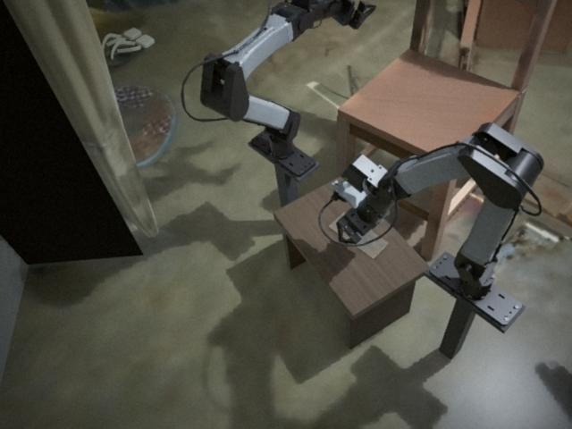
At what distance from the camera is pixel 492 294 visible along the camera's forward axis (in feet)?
3.833

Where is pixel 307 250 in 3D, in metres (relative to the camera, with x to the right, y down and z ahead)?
(0.055, 0.095, 1.395)

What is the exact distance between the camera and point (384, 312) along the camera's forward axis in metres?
1.434

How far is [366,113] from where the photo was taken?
1.444m

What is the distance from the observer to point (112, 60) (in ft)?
7.778

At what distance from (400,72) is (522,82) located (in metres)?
0.325

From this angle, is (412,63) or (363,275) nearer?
(363,275)

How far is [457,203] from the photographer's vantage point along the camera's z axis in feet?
5.120

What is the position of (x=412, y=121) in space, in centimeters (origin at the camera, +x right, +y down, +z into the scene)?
(33.4, -24.7, 141.1)

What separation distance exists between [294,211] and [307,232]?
0.081m

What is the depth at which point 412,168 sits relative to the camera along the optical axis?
1.009 m

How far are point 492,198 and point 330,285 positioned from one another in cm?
53.3

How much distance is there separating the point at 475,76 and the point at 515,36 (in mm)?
842

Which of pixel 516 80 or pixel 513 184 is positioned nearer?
pixel 513 184

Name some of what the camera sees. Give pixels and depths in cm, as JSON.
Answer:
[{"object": "flip flop", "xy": [121, 56], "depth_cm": 238.1}]

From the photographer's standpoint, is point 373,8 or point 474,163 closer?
point 474,163

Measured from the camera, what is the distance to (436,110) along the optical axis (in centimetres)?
142.8

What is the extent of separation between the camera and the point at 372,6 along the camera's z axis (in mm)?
1336
